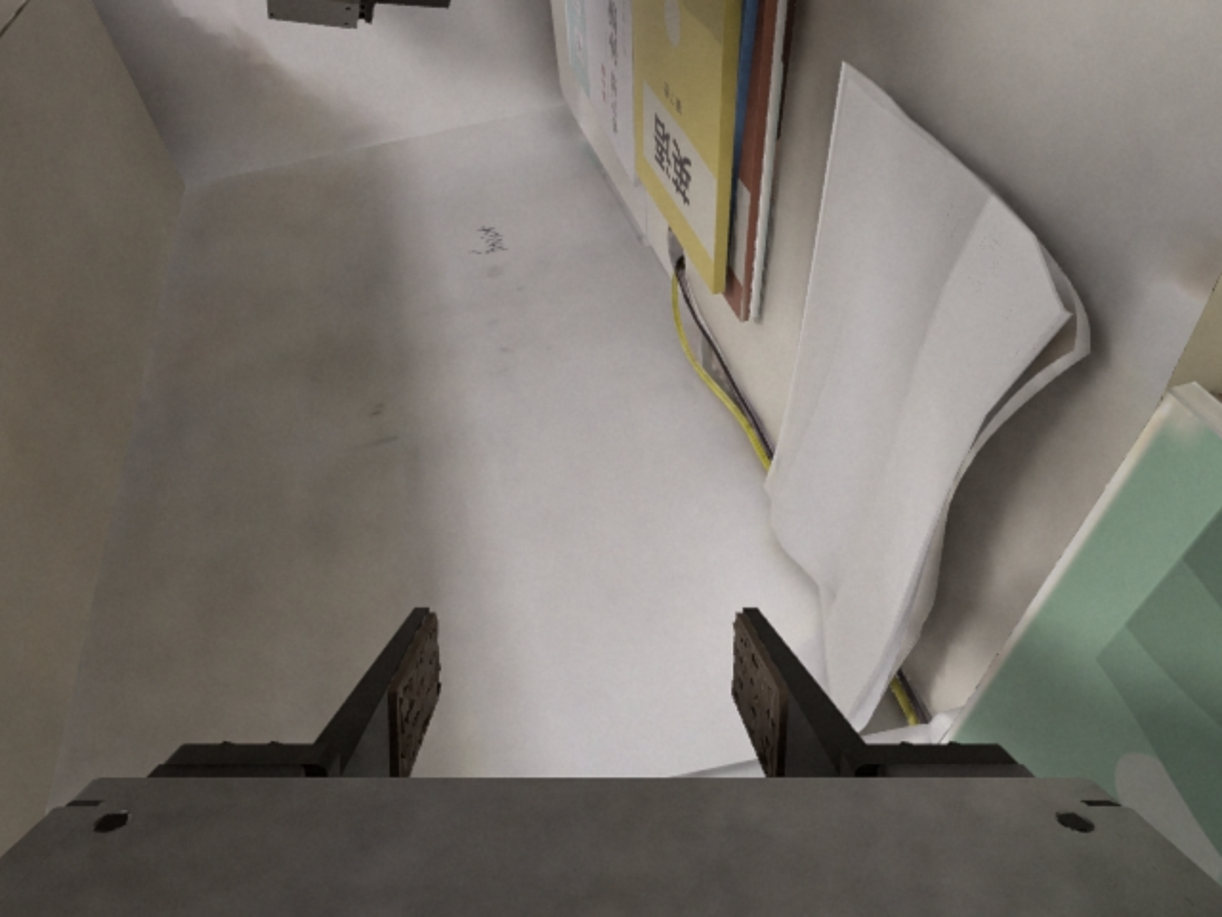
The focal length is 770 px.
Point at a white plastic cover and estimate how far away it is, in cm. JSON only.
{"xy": [927, 363], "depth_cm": 33.1}
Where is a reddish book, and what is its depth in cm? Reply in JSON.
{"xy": [734, 283], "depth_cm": 56.4}
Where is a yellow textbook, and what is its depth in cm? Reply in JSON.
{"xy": [680, 163], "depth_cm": 56.0}
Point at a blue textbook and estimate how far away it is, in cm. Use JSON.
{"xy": [743, 73], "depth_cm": 44.2}
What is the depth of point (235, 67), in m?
1.00
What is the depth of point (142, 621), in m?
0.59
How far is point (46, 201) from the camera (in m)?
0.69
